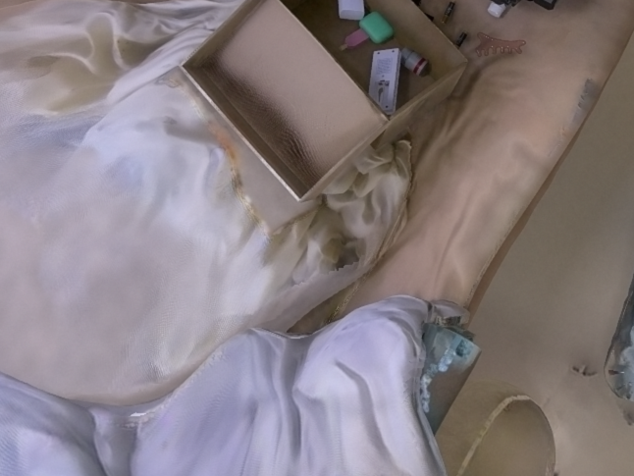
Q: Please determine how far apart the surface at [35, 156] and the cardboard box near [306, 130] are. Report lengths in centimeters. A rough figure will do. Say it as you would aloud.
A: Forty-two centimetres
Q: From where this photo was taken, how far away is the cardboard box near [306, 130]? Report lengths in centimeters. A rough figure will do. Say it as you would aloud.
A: One hundred seventy-eight centimetres
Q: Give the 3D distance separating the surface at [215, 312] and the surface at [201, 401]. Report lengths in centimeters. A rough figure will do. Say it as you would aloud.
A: Fourteen centimetres
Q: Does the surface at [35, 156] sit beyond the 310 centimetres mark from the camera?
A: No
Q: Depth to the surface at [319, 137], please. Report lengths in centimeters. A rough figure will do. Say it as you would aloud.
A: One hundred seventy-seven centimetres
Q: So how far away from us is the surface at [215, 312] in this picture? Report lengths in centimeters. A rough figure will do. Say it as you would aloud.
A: One hundred seventy-five centimetres
